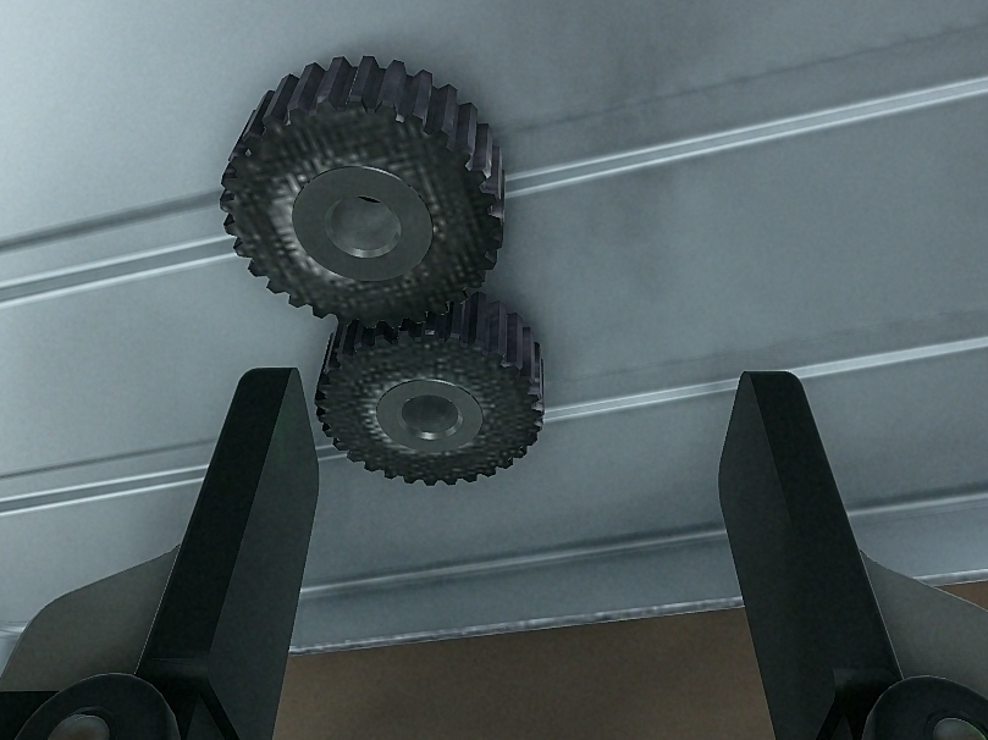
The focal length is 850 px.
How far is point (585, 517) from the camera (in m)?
0.152
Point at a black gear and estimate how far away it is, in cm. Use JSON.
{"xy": [487, 414], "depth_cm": 11.8}
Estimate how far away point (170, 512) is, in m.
0.151
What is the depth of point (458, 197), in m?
0.095
